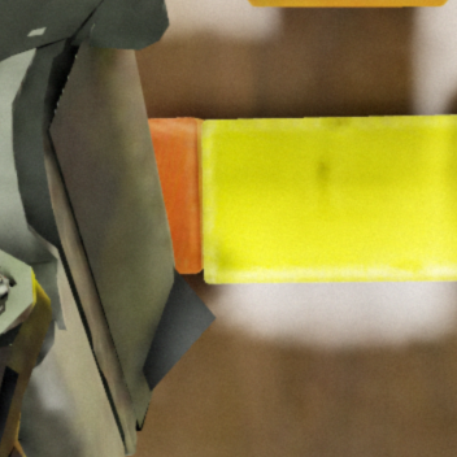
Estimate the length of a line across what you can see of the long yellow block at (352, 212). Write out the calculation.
Actual size ≈ 2.9 cm
Endpoints: (351, 117), (354, 281)
Size in the image = √((354 - 351)² + (281 - 117)²) = 164 px
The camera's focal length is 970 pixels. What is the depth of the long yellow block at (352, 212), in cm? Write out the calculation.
Distance from the camera = focal length × actual size / size in the image = 970 × 2.9 / 164 = 17.2 cm
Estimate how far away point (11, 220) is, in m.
0.084
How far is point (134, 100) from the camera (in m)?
0.111
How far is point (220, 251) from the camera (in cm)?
17.2
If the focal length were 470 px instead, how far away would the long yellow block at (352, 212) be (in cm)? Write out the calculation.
Distance from the camera = focal length × actual size / size in the image = 470 × 2.9 / 164 = 8.3 cm
